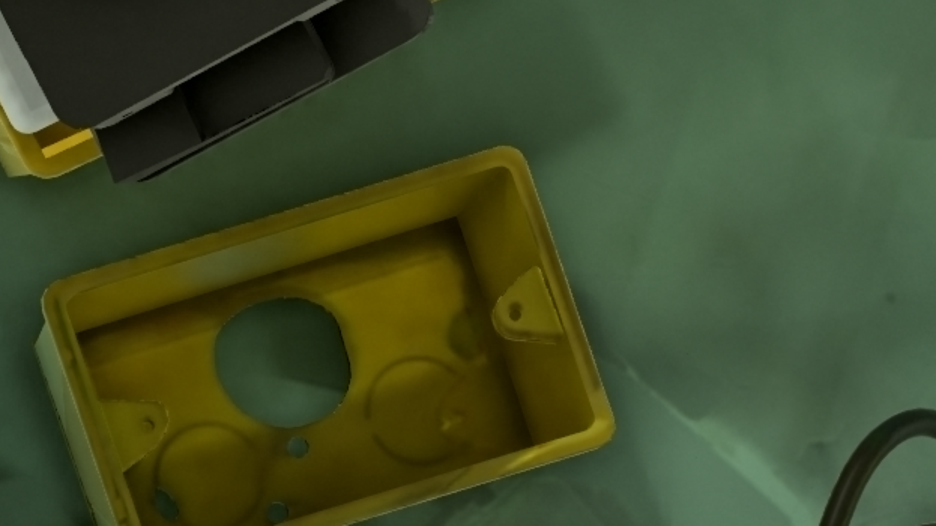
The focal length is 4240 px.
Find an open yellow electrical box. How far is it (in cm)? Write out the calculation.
Location: (457, 239)
Endpoints: (66, 443), (570, 290)
Size in the image = √((570 - 66)² + (443 - 290)²) = 527 px
Real size ≈ 10.9 cm
Depth = focal length · real size / size in the image = 4240 · 10.9 / 527 = 87.7 cm
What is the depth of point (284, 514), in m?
0.905
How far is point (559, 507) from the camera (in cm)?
92.0
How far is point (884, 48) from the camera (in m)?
0.967
